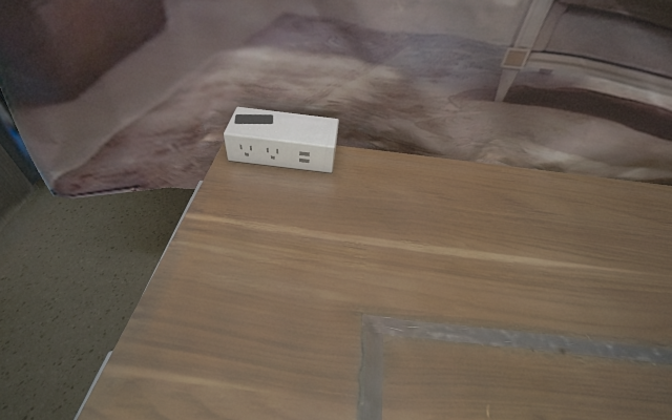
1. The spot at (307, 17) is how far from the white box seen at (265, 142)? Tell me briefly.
Just about 0.154 m.
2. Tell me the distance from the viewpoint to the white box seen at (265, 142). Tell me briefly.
0.449 m, roughly.
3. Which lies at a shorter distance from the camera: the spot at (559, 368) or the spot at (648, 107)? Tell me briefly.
The spot at (559, 368), it seems.
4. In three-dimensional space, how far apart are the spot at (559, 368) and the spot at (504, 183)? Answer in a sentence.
That's roughly 0.251 m.
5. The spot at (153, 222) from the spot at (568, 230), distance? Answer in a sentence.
They're about 1.474 m apart.
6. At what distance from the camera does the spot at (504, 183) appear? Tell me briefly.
Roughly 0.498 m from the viewpoint.
